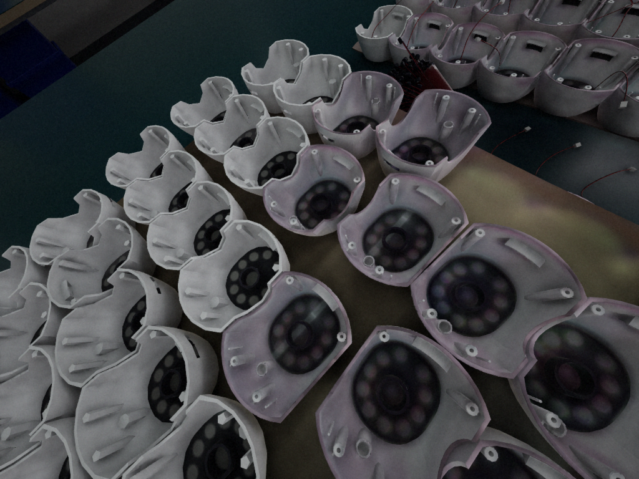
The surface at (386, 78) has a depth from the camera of 20.0 cm.
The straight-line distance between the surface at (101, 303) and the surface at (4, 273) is 14.8 cm.
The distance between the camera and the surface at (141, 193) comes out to 22.4 cm.
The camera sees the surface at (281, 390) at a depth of 13.8 cm.
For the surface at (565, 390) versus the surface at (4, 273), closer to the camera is the surface at (565, 390).
